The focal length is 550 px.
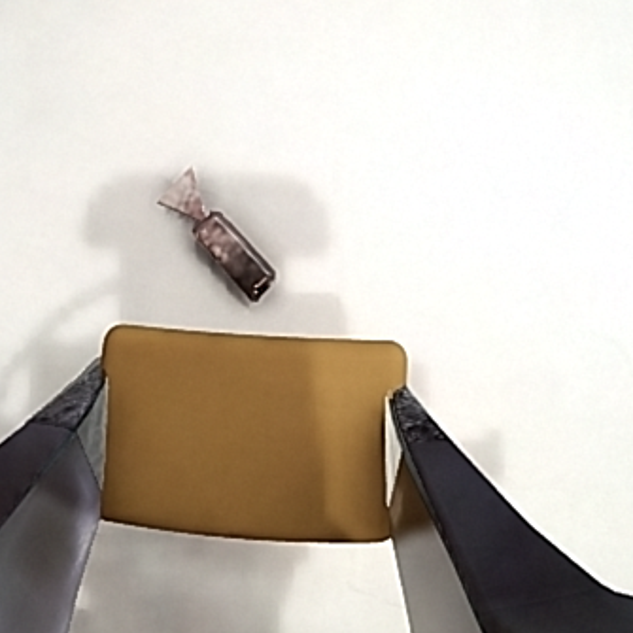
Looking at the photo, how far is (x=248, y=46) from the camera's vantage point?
18.5 centimetres

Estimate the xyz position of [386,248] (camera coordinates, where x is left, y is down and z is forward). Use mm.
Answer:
(-23, -22, 181)

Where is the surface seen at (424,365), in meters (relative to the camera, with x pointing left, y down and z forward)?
(-0.035, 0.017, 0.179)

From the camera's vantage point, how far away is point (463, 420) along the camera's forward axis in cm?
17.8

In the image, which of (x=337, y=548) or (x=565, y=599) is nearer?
(x=565, y=599)

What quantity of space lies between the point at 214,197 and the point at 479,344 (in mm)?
102

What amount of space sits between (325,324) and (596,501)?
0.391 feet

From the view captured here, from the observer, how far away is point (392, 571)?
0.174 metres

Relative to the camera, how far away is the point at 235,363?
0.102 m

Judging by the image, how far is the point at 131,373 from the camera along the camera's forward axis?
10.1 centimetres

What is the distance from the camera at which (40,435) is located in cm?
8.3

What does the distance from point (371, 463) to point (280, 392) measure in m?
0.022

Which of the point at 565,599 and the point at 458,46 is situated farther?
the point at 458,46

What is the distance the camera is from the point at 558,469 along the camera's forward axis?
0.177 metres

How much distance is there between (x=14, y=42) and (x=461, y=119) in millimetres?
185

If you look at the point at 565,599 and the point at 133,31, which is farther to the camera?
the point at 133,31

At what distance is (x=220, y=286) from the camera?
0.179 meters
